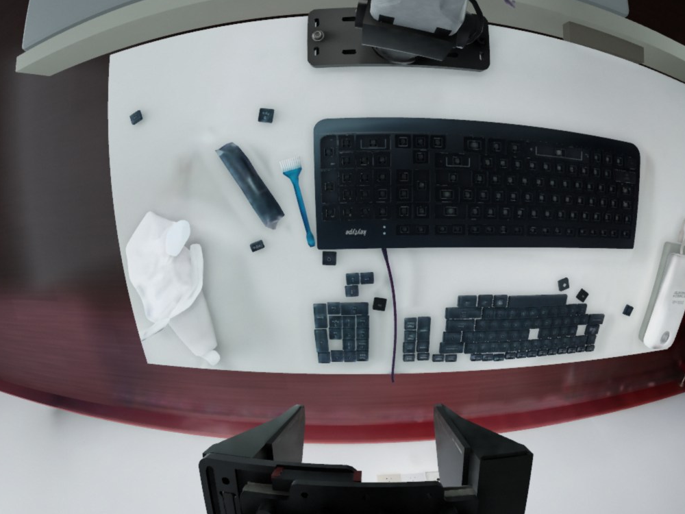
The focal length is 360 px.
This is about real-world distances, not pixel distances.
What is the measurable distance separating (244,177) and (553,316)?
17.10 inches

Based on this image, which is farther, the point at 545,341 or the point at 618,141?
the point at 545,341

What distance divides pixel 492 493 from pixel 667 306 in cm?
50.9

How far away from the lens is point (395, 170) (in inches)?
14.88

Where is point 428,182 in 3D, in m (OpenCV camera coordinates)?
(0.094, -0.083, 0.384)

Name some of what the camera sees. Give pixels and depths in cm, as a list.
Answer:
- black keyboard [421, 202]: 38.4 cm
- white crumpled bag [166, 253]: 40.1 cm
- blue cleaning brush [291, 176]: 39.5 cm
- space bar keycap [534, 299]: 41.5 cm
- white power bank [667, 295]: 37.3 cm

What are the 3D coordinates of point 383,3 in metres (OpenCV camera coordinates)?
(0.021, -0.160, 0.185)

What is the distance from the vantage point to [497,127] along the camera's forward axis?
361 millimetres

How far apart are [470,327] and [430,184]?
0.191m

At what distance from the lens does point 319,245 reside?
0.402m

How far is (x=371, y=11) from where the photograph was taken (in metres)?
0.204

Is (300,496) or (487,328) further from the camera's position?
(487,328)

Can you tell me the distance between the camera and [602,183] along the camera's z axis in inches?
14.40

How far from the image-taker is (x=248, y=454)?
12.0 centimetres

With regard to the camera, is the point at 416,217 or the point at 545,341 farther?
the point at 545,341

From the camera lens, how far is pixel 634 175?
0.351m

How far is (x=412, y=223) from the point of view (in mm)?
390

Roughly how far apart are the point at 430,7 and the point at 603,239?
0.374 m
